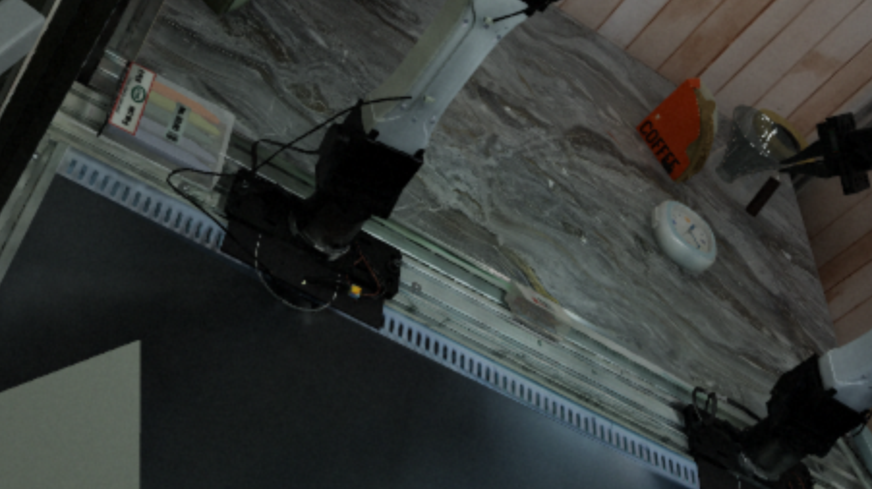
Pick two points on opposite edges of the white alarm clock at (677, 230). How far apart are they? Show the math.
Physical span ≈ 10.8 cm
Opposite edges: (655, 208), (711, 264)
Apparent span = sqrt((711 - 655)^2 + (264 - 208)^2) = 79 px
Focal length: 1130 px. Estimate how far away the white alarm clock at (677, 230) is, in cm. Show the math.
Distance from the camera = focal length * physical span / apparent span = 1130 * 10.8 / 79 = 154.5 cm
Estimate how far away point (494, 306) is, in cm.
126.8
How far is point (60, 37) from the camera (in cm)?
70.7
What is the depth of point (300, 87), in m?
1.322
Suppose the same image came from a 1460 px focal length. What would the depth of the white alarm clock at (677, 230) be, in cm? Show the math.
Distance from the camera = focal length * physical span / apparent span = 1460 * 10.8 / 79 = 199.6 cm
